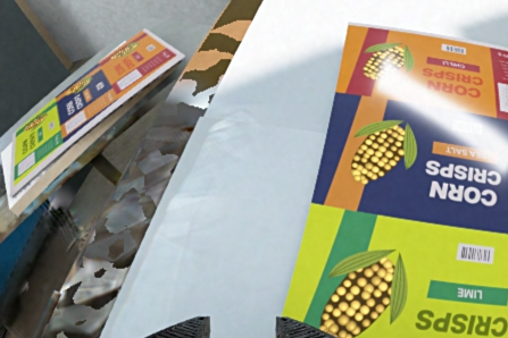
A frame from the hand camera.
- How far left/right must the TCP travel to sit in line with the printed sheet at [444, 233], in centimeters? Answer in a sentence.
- The left/right displacement of the printed sheet at [444, 233] relative to the tool tip is 17.7 centimeters to the right.
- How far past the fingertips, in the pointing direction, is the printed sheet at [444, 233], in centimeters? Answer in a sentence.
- The remaining forward travel before the fingers are even with the printed sheet at [444, 233] is 12.5 centimeters.
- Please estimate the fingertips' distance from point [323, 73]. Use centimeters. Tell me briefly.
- The separation between the fingertips and point [323, 73] measures 34.7 centimeters.
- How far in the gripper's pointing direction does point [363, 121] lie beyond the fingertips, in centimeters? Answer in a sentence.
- Depth-wise, along the approach, point [363, 121] lies in front of the fingers by 22.7 centimeters.
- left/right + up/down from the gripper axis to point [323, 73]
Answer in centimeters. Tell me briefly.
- You'd move 9.6 centimeters to the right and 15.0 centimeters up.
